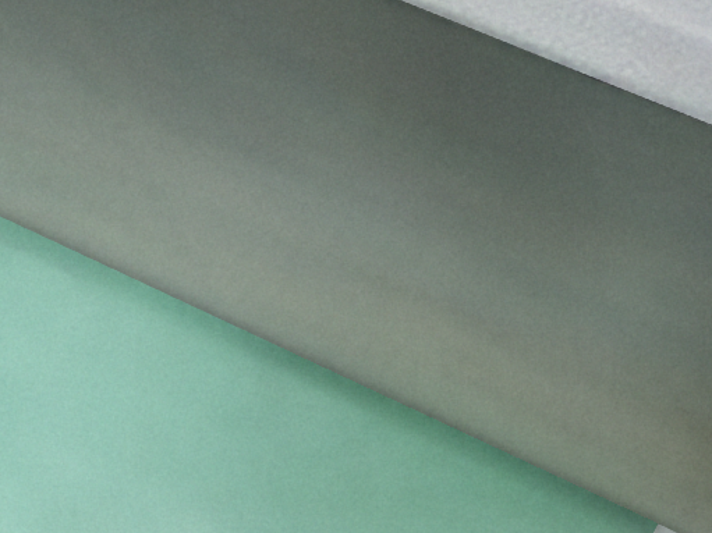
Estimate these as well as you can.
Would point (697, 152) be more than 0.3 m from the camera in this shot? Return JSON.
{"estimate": false}
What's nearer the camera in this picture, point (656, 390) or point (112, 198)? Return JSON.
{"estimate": "point (656, 390)"}
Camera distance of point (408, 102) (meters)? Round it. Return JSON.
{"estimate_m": 0.17}
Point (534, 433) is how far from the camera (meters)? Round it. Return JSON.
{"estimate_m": 0.27}
